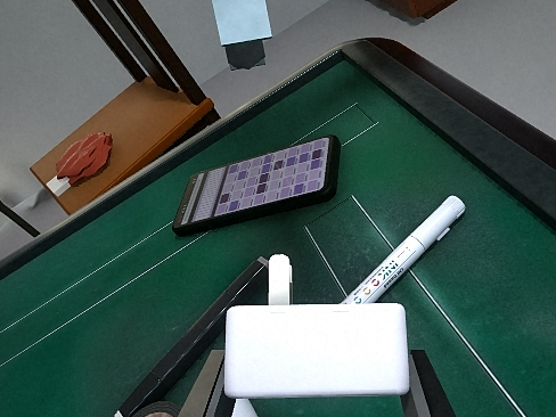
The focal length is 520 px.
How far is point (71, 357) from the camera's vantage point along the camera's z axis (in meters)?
0.454

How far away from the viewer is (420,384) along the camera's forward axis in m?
0.135

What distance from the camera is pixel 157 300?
45.0 centimetres

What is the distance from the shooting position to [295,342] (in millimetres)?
138

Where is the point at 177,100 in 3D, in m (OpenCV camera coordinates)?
(-0.253, -0.273, 1.342)

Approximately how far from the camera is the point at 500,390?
0.266 meters

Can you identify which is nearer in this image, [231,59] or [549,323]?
[231,59]

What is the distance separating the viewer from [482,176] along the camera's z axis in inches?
14.49

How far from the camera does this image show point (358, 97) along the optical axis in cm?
51.2

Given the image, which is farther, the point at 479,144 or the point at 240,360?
the point at 479,144

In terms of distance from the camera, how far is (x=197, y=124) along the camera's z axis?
4.229 ft

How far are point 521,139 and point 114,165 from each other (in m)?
1.048

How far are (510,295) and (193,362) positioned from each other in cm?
22.2

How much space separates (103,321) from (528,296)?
347 millimetres

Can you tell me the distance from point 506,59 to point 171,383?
1.629m

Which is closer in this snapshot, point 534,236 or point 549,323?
point 549,323

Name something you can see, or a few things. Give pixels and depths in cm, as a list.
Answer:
- black marker (170, 362): 37.2 cm
- smartphone (286, 176): 45.9 cm
- white charger (365, 346): 13.6 cm

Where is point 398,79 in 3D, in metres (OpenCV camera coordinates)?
(0.113, -0.122, 0.480)
